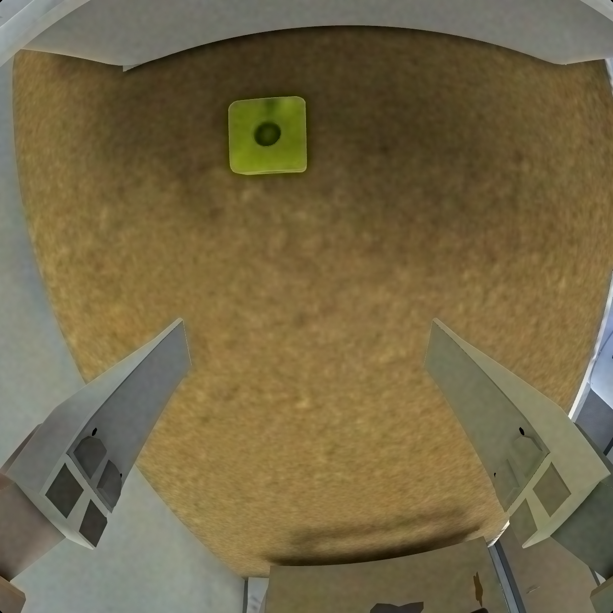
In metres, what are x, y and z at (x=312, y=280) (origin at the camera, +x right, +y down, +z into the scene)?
(0.003, -0.015, 0.169)

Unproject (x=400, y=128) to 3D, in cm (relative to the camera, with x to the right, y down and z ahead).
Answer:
(5.0, -9.6, 13.5)

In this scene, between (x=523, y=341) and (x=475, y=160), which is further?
(x=523, y=341)

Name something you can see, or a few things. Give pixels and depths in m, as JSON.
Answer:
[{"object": "yellow-green block", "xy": [267, 138], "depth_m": 0.117}]

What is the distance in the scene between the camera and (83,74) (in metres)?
0.111

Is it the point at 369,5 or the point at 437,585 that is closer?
the point at 369,5

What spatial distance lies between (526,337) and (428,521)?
0.905 ft

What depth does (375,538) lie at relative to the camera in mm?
306

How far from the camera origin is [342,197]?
0.493 ft

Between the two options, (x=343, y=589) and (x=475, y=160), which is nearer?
(x=475, y=160)

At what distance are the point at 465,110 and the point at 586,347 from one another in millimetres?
240

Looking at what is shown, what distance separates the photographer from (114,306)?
174 mm

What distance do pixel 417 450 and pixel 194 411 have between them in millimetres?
191

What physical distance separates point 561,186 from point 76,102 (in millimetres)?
328

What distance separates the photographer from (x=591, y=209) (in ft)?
0.472

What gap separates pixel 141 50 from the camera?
0.312 feet

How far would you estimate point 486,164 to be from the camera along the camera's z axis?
0.458 feet

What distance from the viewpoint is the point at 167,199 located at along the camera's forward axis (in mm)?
149
